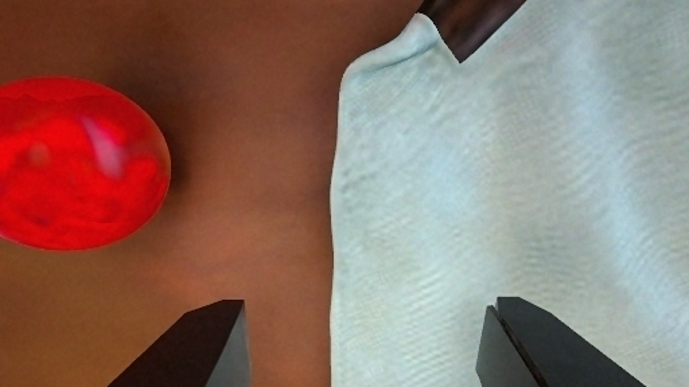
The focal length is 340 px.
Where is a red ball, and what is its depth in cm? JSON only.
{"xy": [96, 163], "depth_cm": 7.5}
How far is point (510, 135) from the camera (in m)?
0.087
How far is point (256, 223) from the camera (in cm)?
10.9
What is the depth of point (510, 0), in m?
0.080
